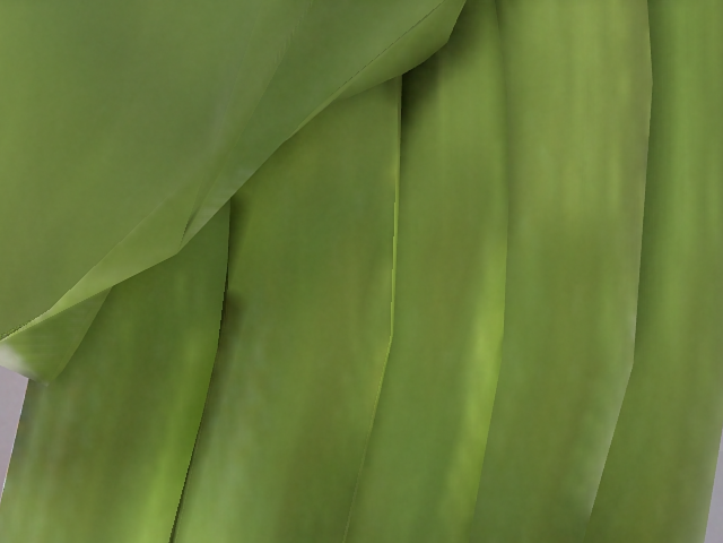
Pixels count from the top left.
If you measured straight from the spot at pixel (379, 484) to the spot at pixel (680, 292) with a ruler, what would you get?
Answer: 0.03m
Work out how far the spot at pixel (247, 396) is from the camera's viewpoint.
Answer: 0.08m
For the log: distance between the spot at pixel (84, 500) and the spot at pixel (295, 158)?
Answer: 0.03m
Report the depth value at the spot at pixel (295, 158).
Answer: 0.07m
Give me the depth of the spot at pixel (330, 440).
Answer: 0.08m
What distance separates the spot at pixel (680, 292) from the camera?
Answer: 0.08m
